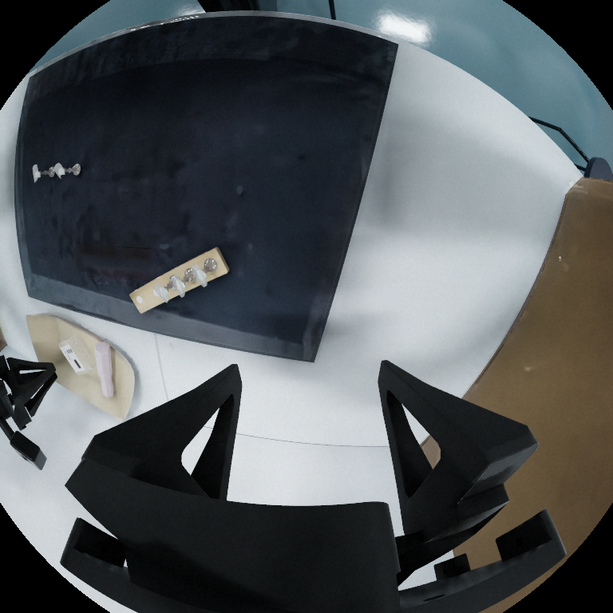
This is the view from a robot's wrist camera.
Say the depth of the clear plastic box at column 69, row 349. (in mm)
228 mm
Which of these two is further from the camera: the surface at column 330, row 195, the surface at column 419, row 480?
the surface at column 330, row 195
What's the depth to the surface at column 53, row 250, in mm?
189 mm
how far is it the surface at column 389, row 392 to the surface at column 53, row 250
(in mm)
373 mm
How much farther from the viewer is the surface at column 369, row 161 than the surface at column 389, row 392, in mm?
70 mm
camera to the surface at column 413, row 388 distance pls
(in mm)
76 mm
The surface at column 100, row 120 — depth, in mm?
133 mm
Estimate the true distance between the surface at column 413, row 388 and the clear plastic box at column 69, row 349. (in mm)
388 mm
